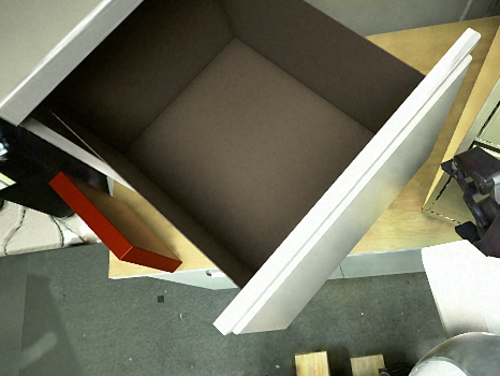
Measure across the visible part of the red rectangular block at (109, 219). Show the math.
True size ≈ 31.7 cm
Opposite edges: (61, 170), (160, 270)
Size in pixels = √((160 − 61)² + (270 − 170)²) = 141 px
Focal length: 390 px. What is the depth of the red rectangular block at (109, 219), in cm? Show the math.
Distance = focal length × true size ÷ size in pixels = 390 × 31.7 ÷ 141 = 87.7 cm
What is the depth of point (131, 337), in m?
1.92
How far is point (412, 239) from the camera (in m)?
0.99
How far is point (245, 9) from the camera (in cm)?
63.8
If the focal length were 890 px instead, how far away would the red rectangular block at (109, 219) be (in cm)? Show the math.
Distance = focal length × true size ÷ size in pixels = 890 × 31.7 ÷ 141 = 200.1 cm
